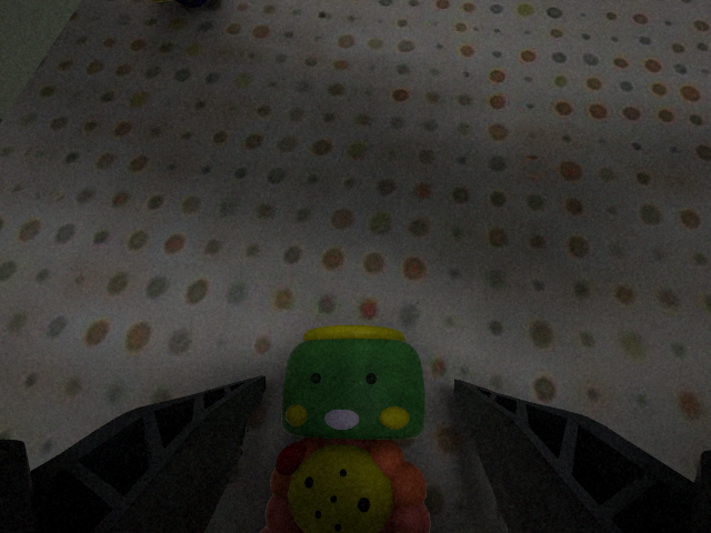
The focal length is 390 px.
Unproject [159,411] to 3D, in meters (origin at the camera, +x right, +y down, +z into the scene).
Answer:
(-0.041, 0.030, 0.080)

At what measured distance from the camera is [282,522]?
9.3 centimetres

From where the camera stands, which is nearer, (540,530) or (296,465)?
(540,530)

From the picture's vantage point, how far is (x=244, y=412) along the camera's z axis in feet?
0.32

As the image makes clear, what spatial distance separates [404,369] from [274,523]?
0.160 ft

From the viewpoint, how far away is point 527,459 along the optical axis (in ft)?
0.23

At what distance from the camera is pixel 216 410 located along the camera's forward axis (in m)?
0.08

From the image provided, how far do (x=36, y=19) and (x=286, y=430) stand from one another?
60.2 cm

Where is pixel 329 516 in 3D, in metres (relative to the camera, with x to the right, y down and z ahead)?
(-0.006, 0.057, 0.088)

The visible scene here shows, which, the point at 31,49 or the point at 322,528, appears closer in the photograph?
the point at 322,528

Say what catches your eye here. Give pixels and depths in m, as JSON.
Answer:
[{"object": "colorful figurine", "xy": [382, 390], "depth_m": 0.098}]

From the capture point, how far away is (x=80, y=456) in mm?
63

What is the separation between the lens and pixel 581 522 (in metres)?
0.06

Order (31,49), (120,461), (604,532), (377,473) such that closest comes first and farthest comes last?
(604,532), (120,461), (377,473), (31,49)

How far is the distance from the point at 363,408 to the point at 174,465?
0.149 feet

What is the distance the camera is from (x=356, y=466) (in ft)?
0.30

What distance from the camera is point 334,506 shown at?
0.09 m

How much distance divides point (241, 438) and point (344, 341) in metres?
0.04
